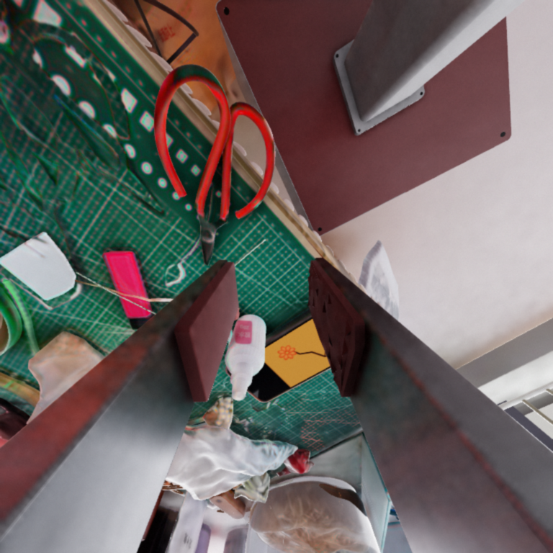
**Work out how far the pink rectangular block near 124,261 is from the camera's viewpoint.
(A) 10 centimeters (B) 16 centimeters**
B

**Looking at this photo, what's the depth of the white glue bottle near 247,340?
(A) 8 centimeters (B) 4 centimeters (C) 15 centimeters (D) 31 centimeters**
C

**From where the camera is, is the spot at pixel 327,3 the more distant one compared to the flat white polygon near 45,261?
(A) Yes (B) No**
A

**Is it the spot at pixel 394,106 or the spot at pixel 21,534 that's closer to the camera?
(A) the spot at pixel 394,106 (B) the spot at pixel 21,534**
B

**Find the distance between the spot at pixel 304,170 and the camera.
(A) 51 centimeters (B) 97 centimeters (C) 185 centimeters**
A

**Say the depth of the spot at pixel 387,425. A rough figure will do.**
3 centimeters

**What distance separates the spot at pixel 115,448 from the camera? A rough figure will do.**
2 centimeters

